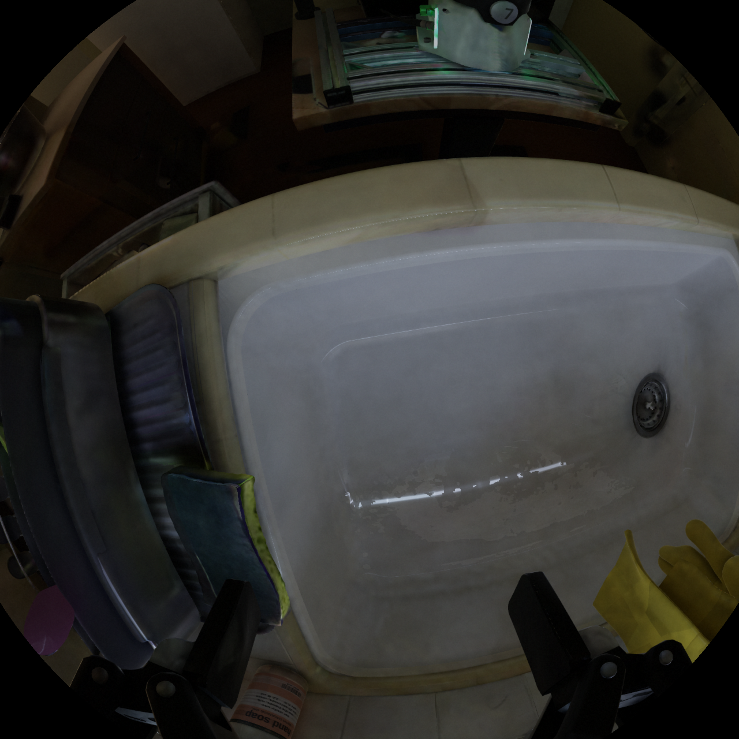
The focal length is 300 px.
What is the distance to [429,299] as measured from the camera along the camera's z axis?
0.322m

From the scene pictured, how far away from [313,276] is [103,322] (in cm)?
18.3

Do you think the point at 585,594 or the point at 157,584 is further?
the point at 585,594

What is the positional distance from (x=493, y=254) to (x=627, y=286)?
0.977 feet

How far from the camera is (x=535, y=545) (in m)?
0.368

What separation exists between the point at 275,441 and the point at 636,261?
1.525 ft

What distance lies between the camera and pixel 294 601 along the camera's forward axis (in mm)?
247

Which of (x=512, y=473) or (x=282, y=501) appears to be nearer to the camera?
(x=282, y=501)

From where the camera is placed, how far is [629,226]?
206 mm

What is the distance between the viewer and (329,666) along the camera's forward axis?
0.803 ft

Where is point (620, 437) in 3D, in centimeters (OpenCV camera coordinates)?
(40.4, 11.0, 35.6)

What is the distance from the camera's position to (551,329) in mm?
366

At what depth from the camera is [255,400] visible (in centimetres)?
27.0

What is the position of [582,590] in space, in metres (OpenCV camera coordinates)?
(0.308, 0.319, 0.273)

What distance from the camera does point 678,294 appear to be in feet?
1.053

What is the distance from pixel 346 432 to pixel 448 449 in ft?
0.454

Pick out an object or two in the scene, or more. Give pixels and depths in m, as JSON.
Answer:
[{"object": "sponge", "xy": [219, 534], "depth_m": 0.154}, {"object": "sink drain strainer", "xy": [648, 392], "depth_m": 0.367}, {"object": "dish rack", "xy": [140, 562], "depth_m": 0.142}]

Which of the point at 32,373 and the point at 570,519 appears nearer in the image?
the point at 32,373
